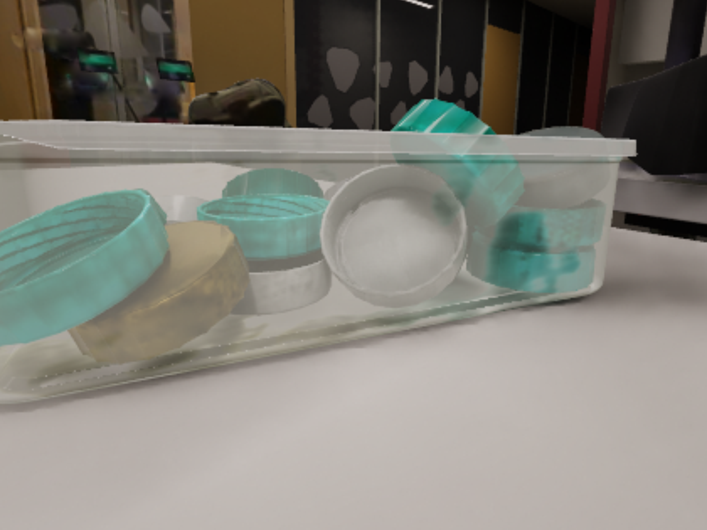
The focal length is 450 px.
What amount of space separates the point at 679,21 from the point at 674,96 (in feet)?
1.105

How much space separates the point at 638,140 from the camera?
0.297 metres

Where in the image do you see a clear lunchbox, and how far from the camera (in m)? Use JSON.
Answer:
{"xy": [54, 286], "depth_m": 0.081}

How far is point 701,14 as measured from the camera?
46.8cm

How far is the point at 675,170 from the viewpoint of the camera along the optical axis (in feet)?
0.849

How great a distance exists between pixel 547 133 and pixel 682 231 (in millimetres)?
318

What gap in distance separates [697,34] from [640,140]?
32.4 cm

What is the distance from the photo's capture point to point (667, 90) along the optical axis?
0.885ft

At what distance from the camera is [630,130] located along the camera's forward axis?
31.2 cm

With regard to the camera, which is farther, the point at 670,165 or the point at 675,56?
the point at 675,56

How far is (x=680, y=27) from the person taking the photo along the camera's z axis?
1.573 ft

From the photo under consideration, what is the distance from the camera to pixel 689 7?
1.538ft

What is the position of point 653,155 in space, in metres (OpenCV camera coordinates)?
(0.195, -0.074, 0.275)

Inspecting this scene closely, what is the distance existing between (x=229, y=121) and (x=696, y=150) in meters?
1.315

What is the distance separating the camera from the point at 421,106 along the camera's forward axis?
0.385ft

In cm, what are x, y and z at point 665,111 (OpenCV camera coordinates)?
(19.9, -10.0, 26.8)
